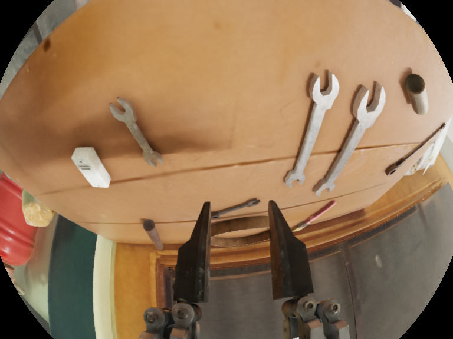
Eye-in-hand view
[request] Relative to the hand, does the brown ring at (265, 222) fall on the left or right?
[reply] Right.
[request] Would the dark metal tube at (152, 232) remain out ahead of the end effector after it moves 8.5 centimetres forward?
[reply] No.
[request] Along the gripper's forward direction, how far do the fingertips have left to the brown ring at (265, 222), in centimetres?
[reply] 7.3 centimetres.
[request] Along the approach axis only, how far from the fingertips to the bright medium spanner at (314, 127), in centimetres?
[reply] 4.2 centimetres.
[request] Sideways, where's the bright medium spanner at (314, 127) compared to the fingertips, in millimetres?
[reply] Right 58 millimetres.
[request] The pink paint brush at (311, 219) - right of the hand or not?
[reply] Yes.
